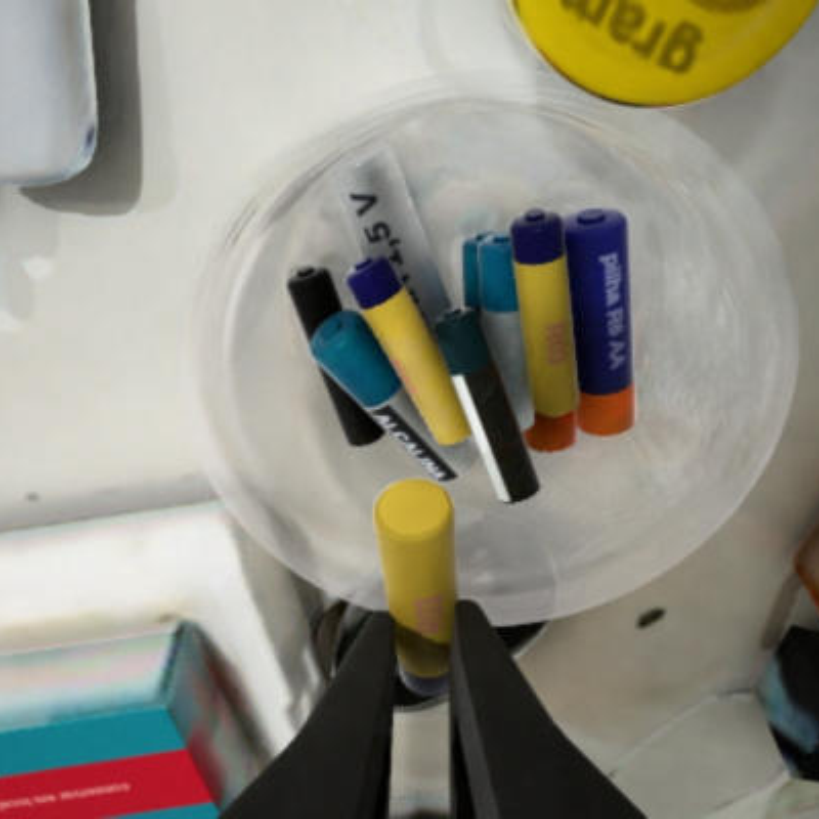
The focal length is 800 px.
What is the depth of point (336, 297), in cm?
16.6
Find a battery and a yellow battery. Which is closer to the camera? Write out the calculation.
Battery: at (611, 355), depth ≈ 15.6 cm
Yellow battery: at (410, 553), depth ≈ 9.2 cm
Comparison: 9.2 < 15.6
Closer: yellow battery
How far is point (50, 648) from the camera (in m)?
0.179
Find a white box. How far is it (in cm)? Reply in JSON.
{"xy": [166, 582], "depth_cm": 17.5}
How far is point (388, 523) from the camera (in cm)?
9.2
